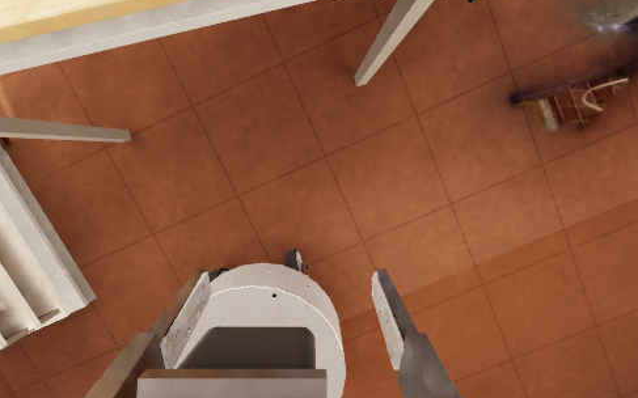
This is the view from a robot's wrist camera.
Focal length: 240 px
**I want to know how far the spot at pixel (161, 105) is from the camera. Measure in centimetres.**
91.8

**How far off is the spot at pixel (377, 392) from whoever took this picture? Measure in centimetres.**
121.7

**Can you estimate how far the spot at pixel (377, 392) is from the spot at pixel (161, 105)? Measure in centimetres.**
158.0

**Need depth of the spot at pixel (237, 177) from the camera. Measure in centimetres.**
98.7

